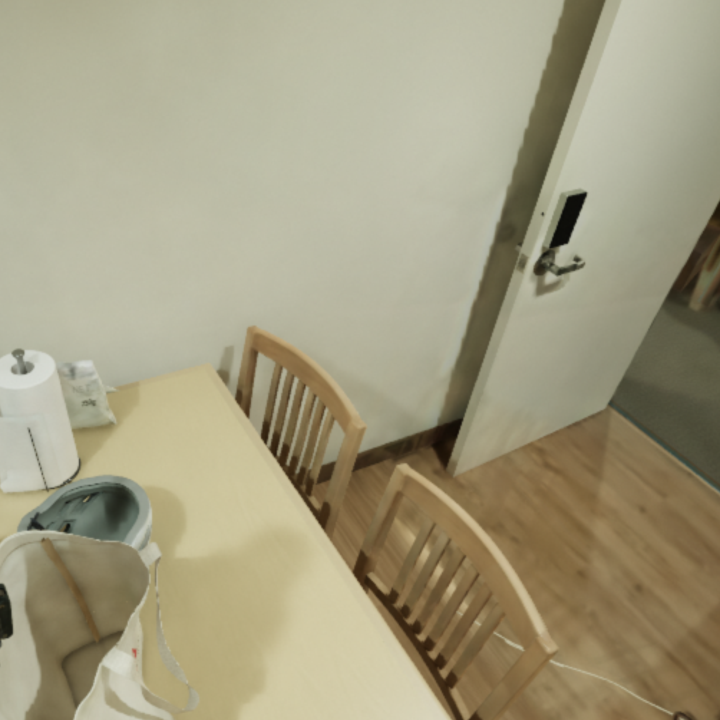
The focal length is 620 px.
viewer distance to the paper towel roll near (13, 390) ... 110 centimetres
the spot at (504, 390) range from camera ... 233 centimetres
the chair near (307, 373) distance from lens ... 157 centimetres
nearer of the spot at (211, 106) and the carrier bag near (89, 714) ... the carrier bag near (89, 714)
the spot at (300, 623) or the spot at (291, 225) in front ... the spot at (300, 623)
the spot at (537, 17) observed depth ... 171 centimetres
